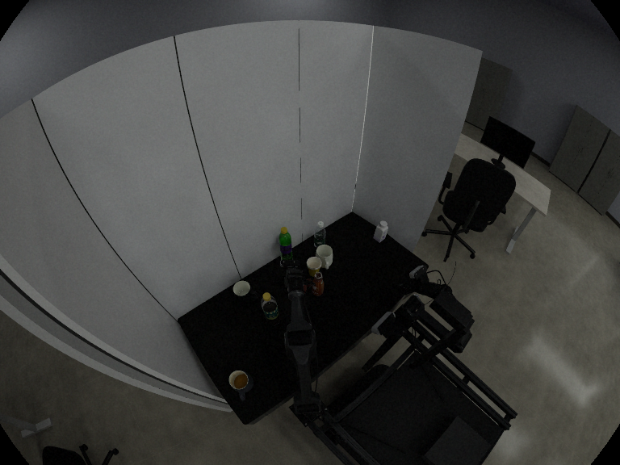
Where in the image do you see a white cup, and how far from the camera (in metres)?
(324, 251), 1.334 metres

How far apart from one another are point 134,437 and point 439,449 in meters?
1.977

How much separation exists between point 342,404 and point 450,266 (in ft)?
5.444

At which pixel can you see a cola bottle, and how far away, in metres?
(270, 318), 1.004 metres

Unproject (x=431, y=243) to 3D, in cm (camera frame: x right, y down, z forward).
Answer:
(126.2, 11.3, 240.0)

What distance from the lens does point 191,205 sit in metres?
0.809

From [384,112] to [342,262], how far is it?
31.14 inches

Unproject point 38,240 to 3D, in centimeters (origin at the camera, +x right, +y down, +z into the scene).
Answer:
(-46.8, 1.5, 24.9)

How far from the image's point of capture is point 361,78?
0.960 metres

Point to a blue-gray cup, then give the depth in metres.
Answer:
[240, 378], 0.894 metres

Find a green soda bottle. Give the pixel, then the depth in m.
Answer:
(282, 244), 1.187 m

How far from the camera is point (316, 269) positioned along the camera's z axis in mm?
1197

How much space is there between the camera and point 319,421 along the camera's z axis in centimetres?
133.7

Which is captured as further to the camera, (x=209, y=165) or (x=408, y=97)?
(x=408, y=97)

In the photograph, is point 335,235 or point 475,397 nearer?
point 475,397

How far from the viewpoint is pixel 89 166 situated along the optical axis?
1.572ft

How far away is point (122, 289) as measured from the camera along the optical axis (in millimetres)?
592

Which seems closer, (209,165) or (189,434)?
(209,165)

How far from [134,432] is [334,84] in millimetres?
2521

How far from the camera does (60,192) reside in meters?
0.385

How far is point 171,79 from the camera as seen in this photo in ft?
1.694
